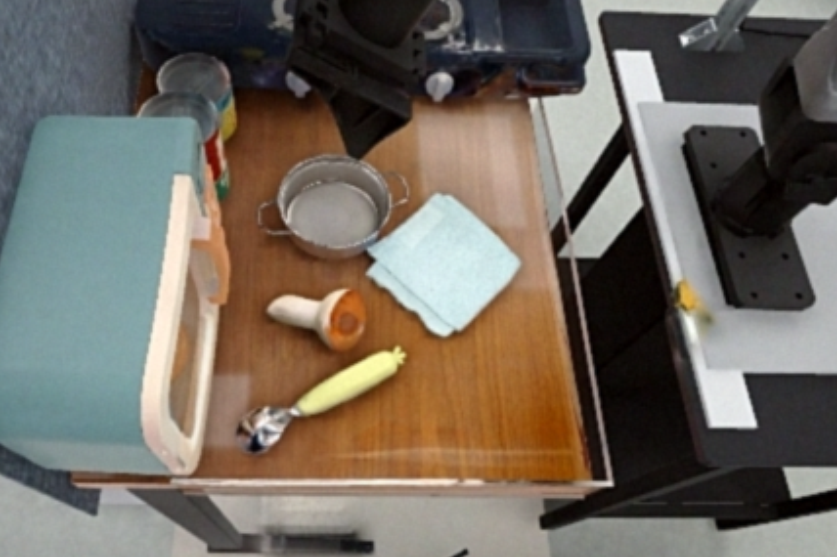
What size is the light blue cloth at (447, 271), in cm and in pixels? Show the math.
Physical size ~ 10.8 cm
Edge pixels: (401, 225), (484, 308)
Size in the image = sqrt((484 - 401)**2 + (308 - 225)**2) = 117 px
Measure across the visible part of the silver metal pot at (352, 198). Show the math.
Physical size ~ 10.0 cm
Edge pixels: (283, 180), (382, 227)
Size in the image = sqrt((382 - 283)**2 + (227 - 180)**2) = 110 px
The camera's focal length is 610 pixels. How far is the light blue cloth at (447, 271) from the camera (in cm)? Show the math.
Distance = focal length * physical size / size in the image = 610 * 10.8 / 117 = 56.3 cm
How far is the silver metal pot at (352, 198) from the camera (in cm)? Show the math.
Distance = focal length * physical size / size in the image = 610 * 10.0 / 110 = 55.5 cm
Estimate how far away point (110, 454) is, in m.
0.378
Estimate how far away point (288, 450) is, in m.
0.478
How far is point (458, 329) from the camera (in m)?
0.518
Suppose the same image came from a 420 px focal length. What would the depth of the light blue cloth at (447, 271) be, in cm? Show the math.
Distance = focal length * physical size / size in the image = 420 * 10.8 / 117 = 38.8 cm
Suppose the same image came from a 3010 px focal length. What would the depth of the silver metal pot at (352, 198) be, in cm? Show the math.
Distance = focal length * physical size / size in the image = 3010 * 10.0 / 110 = 273.6 cm
